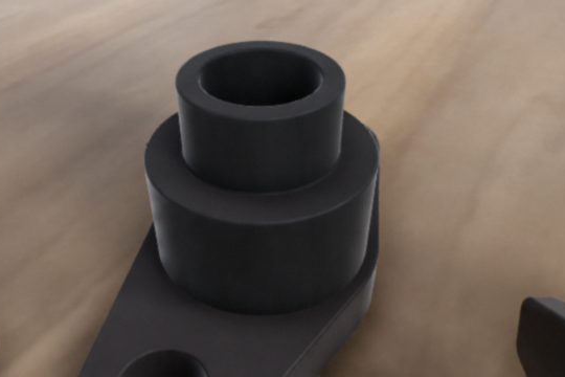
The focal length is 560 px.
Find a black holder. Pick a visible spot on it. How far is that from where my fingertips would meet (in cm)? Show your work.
Where the fingertips would meet: pixel (255, 328), depth ≈ 9.2 cm
Black holder: pixel (249, 120), depth ≈ 8.6 cm
Ahead = object depth - fingertip depth = 8.6 - 9.2 = -0.6 cm
Right of the fingertips ≈ -0.1 cm
Down from the fingertips ≈ -3.3 cm
Straight-line distance = √(ahead² + right² + down²) = √((-0.6)² + (-0.1)² + (-3.3)²) = 3.4 cm
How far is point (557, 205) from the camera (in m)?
0.148
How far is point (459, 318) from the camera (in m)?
0.119
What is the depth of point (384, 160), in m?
0.164
